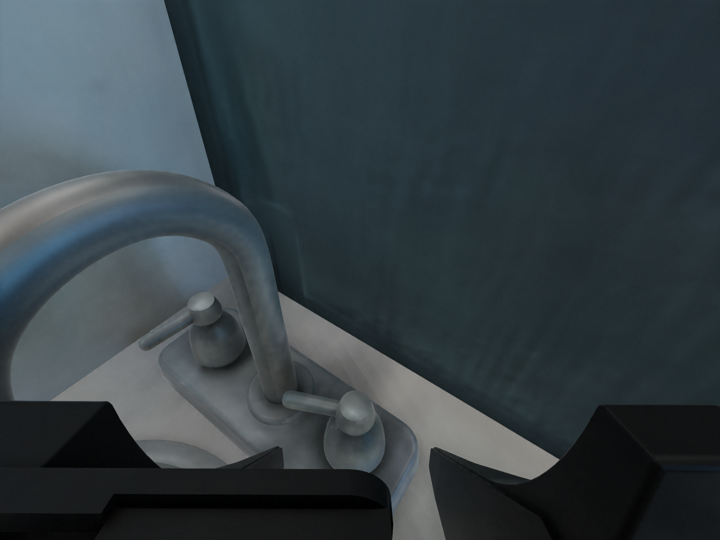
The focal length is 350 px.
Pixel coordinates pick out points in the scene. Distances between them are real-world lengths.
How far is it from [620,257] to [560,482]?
0.327ft

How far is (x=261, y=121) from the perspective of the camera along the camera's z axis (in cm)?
21.2

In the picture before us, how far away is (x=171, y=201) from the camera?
0.282ft

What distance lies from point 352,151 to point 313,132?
2.7 cm

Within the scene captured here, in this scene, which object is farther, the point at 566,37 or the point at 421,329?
the point at 421,329

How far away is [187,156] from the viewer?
21.4 centimetres

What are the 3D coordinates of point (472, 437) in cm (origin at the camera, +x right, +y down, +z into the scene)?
(6.3, 9.4, 19.7)

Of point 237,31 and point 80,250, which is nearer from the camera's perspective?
point 80,250

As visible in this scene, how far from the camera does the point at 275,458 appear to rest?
136mm

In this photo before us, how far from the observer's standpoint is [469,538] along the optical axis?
0.335ft

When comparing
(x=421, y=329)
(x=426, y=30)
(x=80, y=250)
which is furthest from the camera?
(x=421, y=329)

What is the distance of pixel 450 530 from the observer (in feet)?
0.39

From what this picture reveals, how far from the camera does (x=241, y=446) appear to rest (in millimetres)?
186

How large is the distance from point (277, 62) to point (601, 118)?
0.15 metres

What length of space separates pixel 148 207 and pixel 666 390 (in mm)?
198

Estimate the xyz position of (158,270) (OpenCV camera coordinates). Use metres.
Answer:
(-0.132, 0.000, 0.230)

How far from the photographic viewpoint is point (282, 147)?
213mm
